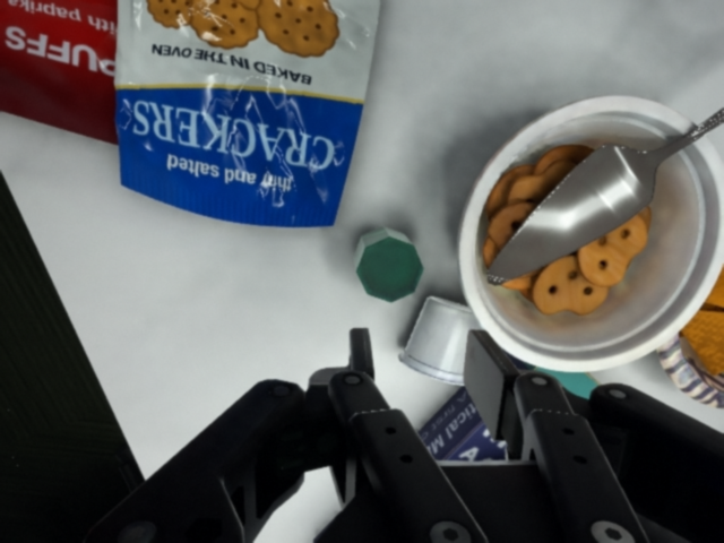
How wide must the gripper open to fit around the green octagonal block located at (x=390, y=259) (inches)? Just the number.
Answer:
1.5
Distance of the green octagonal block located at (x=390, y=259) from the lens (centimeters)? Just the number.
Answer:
27.3
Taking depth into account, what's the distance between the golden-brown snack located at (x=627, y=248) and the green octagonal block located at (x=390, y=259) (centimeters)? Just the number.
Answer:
14.9
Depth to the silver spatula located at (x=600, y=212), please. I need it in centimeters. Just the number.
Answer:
27.4
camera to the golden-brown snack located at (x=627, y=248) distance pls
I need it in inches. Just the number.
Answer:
11.5
